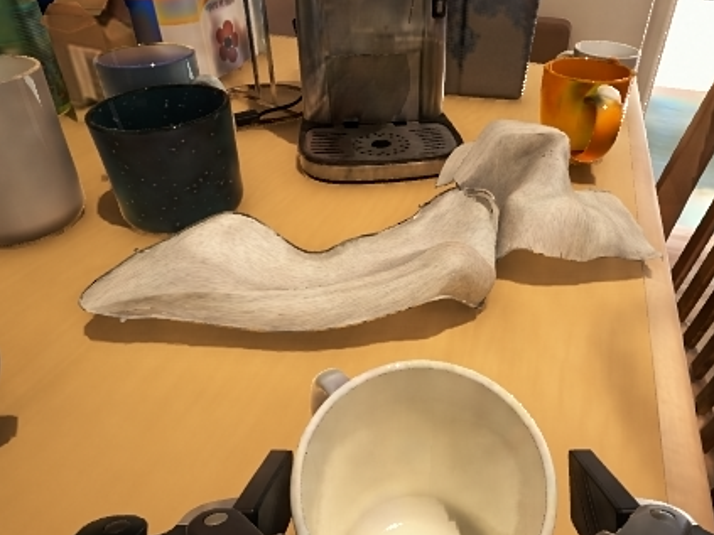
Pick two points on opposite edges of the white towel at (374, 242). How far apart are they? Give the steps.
Physical span: about 35.5 cm
Edges: (99, 313), (590, 187)
Span in pixels = sqrt((590 - 99)^2 + (313 - 187)^2) = 507 px
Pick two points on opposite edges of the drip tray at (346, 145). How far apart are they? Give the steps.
Physical span: about 15.2 cm
Edges: (307, 144), (453, 137)
Span in pixels = sqrt((453 - 307)^2 + (144 - 137)^2) = 146 px
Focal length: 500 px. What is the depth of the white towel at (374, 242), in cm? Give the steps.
Depth = focal length * physical span / span in pixels = 500 * 35.5 / 507 = 35.0 cm
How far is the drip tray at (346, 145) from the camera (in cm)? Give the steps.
Depth = focal length * physical span / span in pixels = 500 * 15.2 / 146 = 52.1 cm
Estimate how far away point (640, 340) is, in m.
0.316
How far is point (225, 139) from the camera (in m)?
0.397
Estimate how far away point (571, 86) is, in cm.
47.1
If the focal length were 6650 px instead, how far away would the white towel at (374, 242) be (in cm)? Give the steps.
Depth = focal length * physical span / span in pixels = 6650 * 35.5 / 507 = 465.6 cm
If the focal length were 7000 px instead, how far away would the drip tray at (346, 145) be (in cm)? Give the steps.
Depth = focal length * physical span / span in pixels = 7000 * 15.2 / 146 = 728.8 cm
